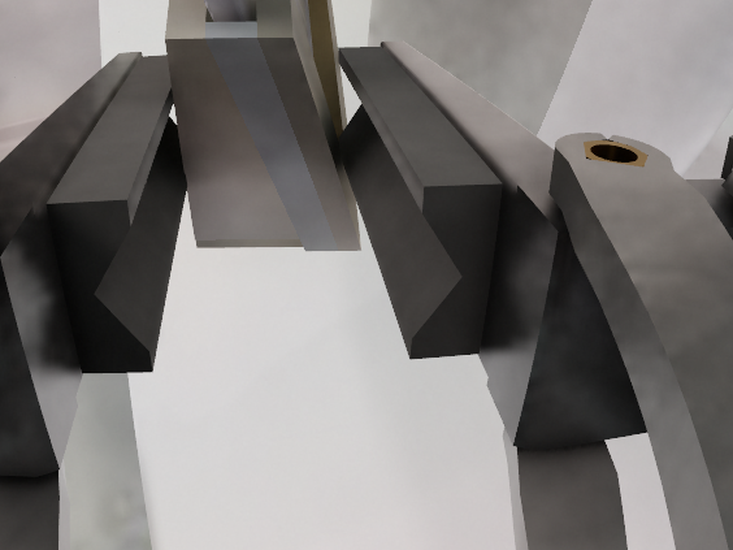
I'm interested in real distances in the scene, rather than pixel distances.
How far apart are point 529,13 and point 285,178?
0.06 m

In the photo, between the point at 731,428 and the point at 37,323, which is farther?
the point at 37,323

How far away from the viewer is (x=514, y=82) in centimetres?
14.1

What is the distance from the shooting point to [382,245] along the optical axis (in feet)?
0.28

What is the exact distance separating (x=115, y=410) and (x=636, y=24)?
92.7cm

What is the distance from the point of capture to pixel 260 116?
94 millimetres

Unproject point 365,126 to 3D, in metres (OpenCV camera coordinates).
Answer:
(0.000, -0.024, 0.110)

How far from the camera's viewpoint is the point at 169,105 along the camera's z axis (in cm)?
8.7

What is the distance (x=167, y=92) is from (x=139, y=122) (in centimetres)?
1.3

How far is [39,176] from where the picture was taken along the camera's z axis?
5.8 cm

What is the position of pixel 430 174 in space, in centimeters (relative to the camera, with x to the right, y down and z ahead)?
(0.6, -0.9, 6.3)

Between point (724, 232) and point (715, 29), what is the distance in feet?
0.34

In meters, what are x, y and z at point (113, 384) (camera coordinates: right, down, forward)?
(-0.362, 0.163, 0.933)

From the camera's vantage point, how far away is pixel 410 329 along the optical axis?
7.0 centimetres

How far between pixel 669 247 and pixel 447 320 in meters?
0.03

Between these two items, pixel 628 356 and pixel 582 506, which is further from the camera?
pixel 582 506

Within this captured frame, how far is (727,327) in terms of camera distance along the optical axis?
0.03m

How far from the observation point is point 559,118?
14.4 centimetres

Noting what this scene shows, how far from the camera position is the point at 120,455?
2.913 feet

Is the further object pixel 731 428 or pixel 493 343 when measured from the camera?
pixel 493 343

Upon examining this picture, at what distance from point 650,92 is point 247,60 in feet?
0.30
